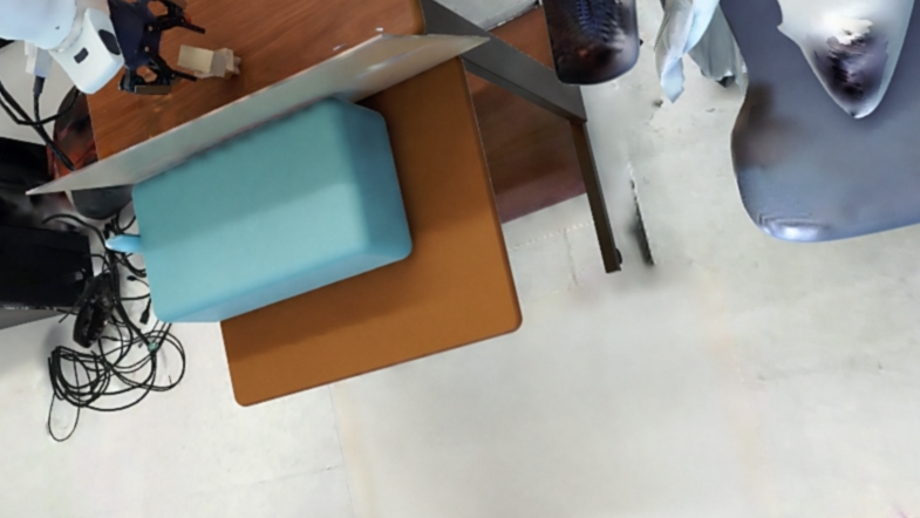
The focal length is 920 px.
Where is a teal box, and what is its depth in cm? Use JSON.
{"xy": [312, 217], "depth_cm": 124.5}
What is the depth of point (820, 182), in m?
1.168
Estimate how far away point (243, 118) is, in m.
1.217
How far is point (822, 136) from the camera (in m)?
1.168
